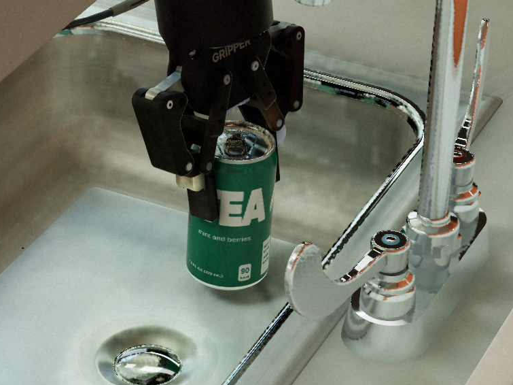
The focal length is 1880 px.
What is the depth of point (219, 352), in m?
1.242
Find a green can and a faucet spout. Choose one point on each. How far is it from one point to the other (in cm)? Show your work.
Green can: at (241, 183), depth ≈ 122.4 cm
Faucet spout: at (437, 128), depth ≈ 103.6 cm
Difference across the image ≈ 11.4 cm
Depth difference = 122.4 - 103.6 = 18.8 cm
Total distance = sqrt(difference across the image^2 + depth difference^2) = sqrt(11.4^2 + 18.8^2) = 22.0 cm
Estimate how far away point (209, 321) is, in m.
1.269
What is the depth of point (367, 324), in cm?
104.8
